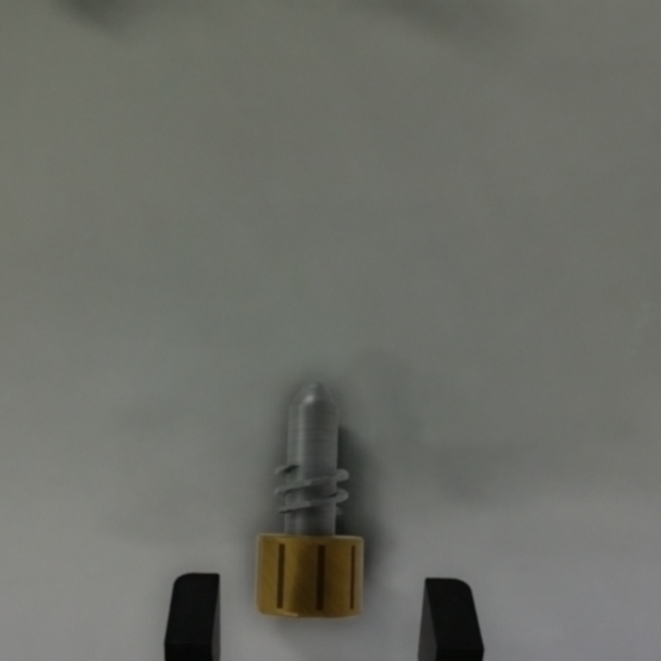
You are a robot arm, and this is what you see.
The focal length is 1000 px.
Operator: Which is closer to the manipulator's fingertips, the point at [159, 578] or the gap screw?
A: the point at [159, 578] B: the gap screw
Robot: B
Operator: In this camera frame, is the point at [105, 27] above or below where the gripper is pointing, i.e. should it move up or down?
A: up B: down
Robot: A
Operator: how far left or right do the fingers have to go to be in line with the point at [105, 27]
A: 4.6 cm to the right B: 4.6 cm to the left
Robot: B
